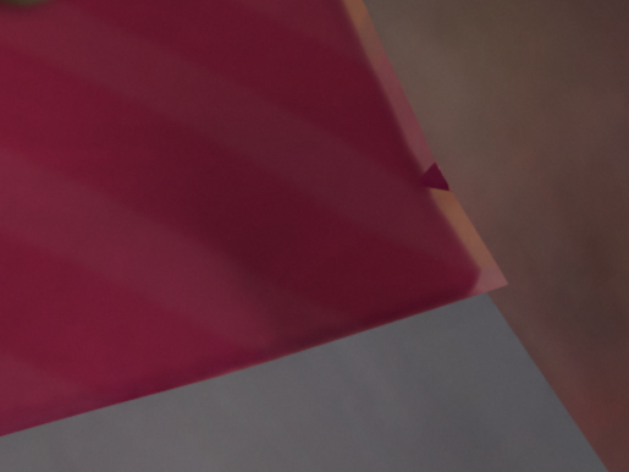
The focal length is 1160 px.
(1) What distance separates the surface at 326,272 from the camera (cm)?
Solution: Around 10 centimeters.
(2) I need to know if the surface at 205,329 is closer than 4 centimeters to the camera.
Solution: no
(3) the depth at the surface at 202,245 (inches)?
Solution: It's about 4 inches away.
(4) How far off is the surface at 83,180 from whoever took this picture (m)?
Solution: 0.09 meters, roughly.
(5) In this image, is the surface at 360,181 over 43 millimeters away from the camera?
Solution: yes
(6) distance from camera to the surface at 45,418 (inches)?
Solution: Roughly 3 inches.
